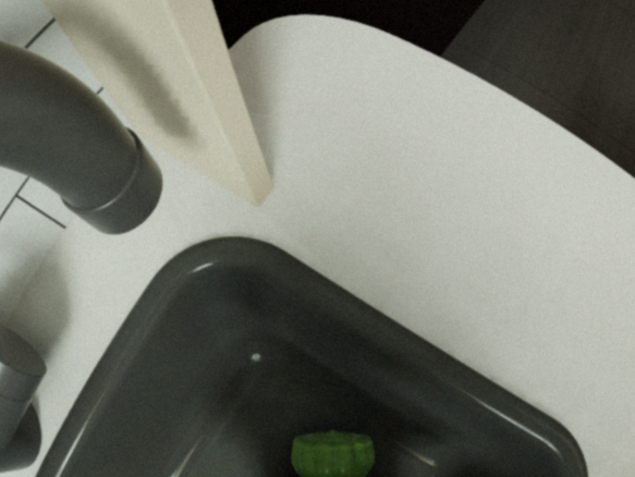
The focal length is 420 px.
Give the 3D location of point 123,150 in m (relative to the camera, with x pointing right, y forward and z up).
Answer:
(-0.037, 0.072, 0.017)

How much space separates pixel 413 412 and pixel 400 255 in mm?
67

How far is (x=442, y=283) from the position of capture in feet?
0.45

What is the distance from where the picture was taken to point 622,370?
0.396ft

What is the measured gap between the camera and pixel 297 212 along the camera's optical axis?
149 millimetres

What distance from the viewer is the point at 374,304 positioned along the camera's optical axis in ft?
0.45

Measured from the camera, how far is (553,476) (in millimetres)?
112

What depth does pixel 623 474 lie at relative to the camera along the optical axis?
0.352 ft

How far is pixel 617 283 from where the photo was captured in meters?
0.13

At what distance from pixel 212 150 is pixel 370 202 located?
0.06m

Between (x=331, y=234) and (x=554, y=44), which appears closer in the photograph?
(x=331, y=234)

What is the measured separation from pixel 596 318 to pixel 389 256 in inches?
3.26

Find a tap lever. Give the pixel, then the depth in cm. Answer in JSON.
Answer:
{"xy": [0, 356], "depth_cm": 10.1}

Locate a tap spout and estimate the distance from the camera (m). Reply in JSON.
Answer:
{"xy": [50, 124], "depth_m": 0.053}

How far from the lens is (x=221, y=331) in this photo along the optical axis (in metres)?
0.17

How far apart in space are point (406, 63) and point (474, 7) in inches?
38.53

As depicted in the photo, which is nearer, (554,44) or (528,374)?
(528,374)

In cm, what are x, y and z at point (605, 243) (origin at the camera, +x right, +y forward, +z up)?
(11.3, 13.8, 0.0)

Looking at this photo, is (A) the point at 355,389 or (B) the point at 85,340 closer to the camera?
(B) the point at 85,340
